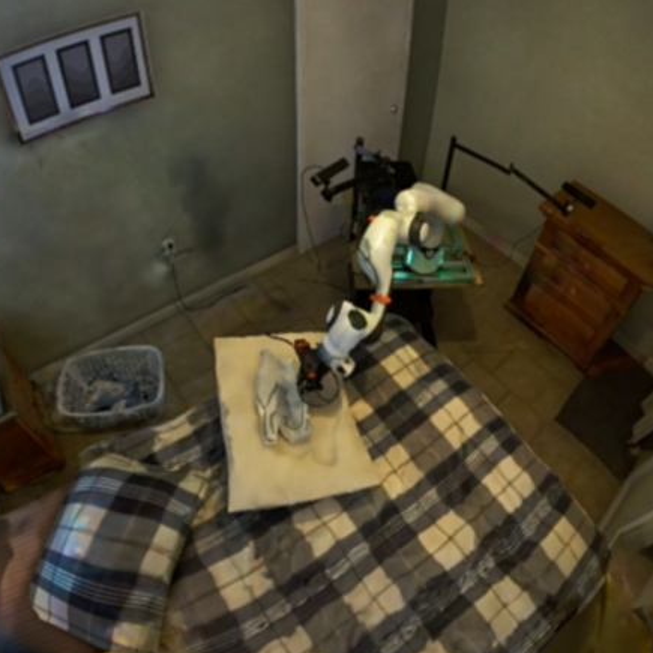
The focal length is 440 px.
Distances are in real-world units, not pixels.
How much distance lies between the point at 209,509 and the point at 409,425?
75.4 centimetres

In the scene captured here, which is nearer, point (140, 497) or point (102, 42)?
point (140, 497)

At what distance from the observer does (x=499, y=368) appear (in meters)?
2.568

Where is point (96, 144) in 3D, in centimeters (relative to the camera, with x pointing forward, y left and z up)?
(166.9, 102.9, 81.5)

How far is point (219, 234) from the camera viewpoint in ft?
8.339

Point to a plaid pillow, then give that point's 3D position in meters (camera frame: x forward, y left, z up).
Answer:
(123, 526), at (1.125, 0.582, -0.615)

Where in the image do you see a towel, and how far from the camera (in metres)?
[270, 388], 1.480 metres

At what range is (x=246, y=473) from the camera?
126.1 cm

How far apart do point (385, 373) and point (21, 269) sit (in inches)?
70.43

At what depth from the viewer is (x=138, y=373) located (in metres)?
2.352

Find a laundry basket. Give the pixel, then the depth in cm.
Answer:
(75,365), 217.1 cm

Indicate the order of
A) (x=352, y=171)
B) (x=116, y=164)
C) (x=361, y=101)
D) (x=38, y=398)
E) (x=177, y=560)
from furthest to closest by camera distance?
1. (x=352, y=171)
2. (x=361, y=101)
3. (x=38, y=398)
4. (x=116, y=164)
5. (x=177, y=560)

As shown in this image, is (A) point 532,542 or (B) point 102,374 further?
(B) point 102,374

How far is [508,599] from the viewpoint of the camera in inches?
44.34

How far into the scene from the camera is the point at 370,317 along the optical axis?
1375mm

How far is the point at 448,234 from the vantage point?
7.216 feet

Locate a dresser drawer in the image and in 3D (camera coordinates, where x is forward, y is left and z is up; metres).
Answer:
(581,255), at (2.169, -1.445, 0.356)

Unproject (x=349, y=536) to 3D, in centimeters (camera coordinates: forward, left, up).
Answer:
(129.4, -8.6, -66.9)

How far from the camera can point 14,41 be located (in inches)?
43.83

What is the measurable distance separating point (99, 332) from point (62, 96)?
56.81 inches

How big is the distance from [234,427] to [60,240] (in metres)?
1.342
